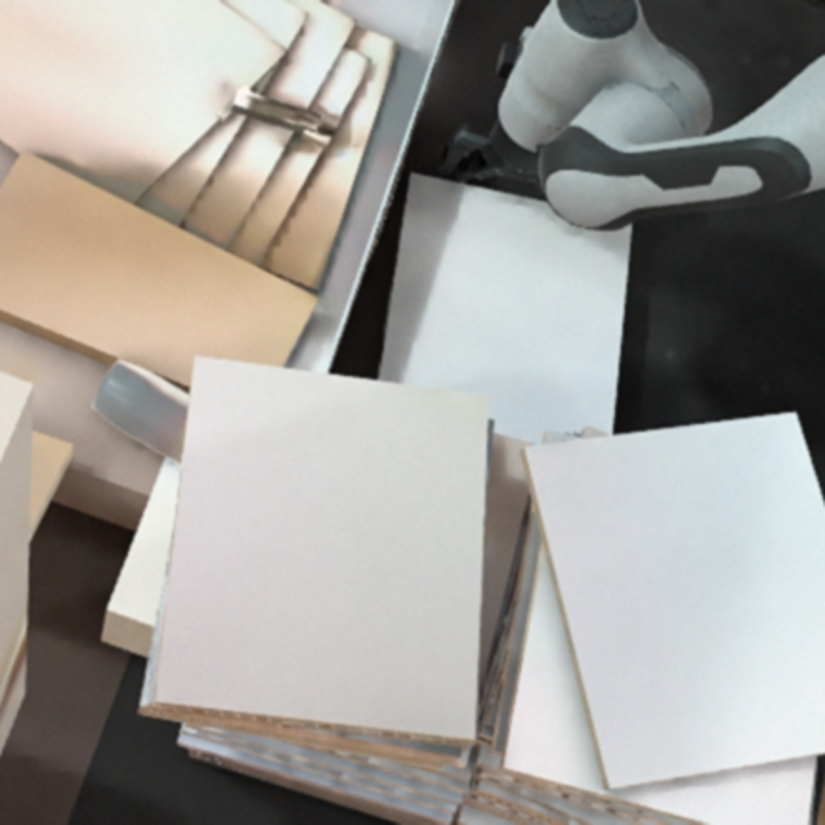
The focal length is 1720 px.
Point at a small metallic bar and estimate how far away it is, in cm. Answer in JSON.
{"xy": [266, 109], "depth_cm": 165.4}
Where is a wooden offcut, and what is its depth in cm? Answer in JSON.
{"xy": [16, 274], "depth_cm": 156.4}
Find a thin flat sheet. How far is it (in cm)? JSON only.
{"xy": [256, 149], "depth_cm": 165.6}
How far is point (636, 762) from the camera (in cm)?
129.8
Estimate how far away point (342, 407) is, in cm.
134.7
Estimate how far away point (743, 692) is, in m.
1.330
